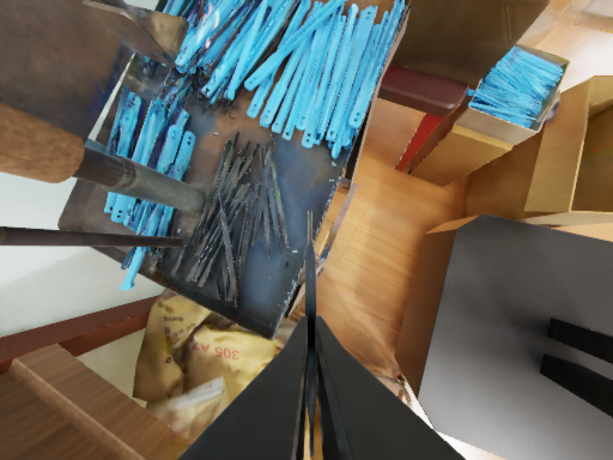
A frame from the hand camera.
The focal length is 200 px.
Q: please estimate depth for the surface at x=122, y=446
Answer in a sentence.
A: That's 210 millimetres.
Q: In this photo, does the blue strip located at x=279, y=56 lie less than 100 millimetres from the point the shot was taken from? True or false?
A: false
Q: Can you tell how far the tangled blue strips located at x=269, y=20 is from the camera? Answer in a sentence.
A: Its depth is about 208 millimetres.
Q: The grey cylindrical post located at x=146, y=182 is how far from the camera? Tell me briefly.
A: Looks like 147 millimetres.
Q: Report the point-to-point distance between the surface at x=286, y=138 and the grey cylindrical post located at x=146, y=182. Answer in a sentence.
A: They're about 131 millimetres apart.
